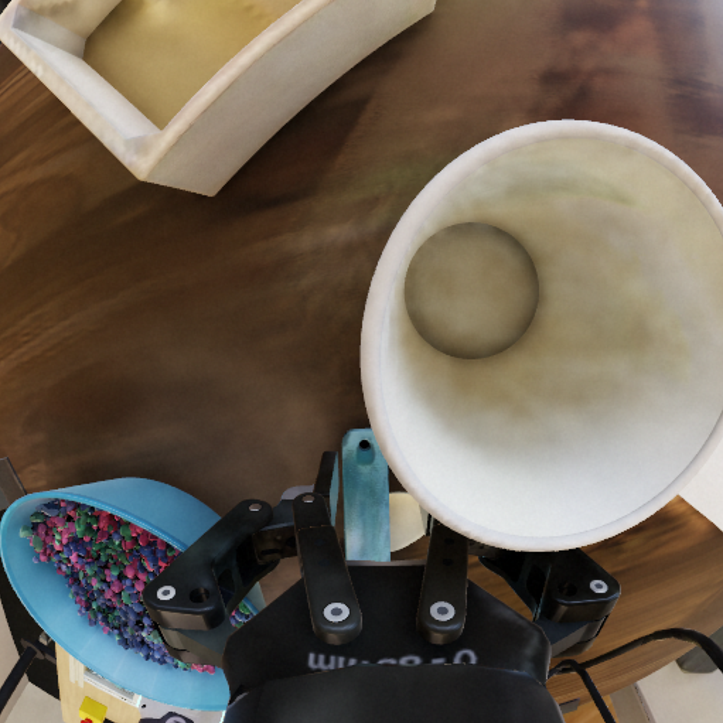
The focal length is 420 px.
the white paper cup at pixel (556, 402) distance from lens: 12.7 centimetres
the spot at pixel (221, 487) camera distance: 20.7 centimetres
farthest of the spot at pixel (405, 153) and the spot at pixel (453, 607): the spot at pixel (405, 153)
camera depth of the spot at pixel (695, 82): 13.6 centimetres
